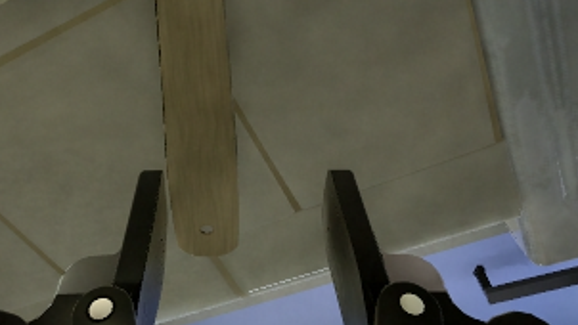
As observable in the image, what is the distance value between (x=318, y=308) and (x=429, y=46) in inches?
71.59

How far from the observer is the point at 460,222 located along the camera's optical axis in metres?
0.202

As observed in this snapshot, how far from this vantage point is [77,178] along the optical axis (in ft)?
0.564

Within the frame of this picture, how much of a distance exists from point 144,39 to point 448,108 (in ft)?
0.342

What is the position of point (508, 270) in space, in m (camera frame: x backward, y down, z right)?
(-1.797, 0.357, 0.735)

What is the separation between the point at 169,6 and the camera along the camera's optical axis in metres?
0.129

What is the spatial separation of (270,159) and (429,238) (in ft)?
0.254

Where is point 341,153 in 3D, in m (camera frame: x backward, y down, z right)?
(-0.176, -0.004, 0.018)

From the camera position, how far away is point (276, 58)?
14.7cm

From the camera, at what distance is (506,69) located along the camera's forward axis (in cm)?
15.9

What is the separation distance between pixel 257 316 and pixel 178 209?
179.0cm

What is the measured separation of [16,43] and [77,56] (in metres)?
0.019

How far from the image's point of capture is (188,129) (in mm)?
160

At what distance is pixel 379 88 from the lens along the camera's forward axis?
159 millimetres

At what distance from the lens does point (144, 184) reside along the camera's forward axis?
11.8cm

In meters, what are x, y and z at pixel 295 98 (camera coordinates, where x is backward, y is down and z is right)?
(-0.158, -0.022, 0.001)

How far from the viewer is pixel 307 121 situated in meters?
0.164
